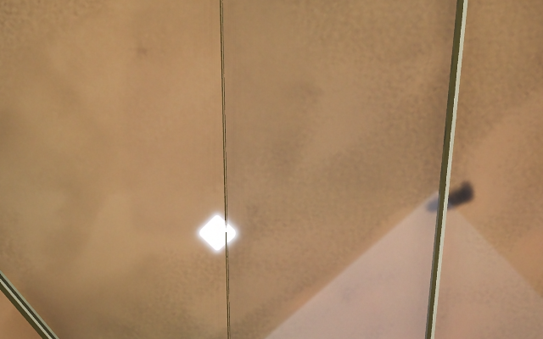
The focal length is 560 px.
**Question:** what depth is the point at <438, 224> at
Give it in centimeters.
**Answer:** about 13.3 cm

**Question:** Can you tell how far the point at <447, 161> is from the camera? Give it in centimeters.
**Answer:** about 12.9 cm

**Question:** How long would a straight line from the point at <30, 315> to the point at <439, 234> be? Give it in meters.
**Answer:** about 0.110 m

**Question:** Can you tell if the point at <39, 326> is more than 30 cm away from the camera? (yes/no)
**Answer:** no

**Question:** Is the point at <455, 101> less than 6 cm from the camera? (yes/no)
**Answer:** no

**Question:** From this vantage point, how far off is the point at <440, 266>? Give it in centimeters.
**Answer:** about 13.6 cm

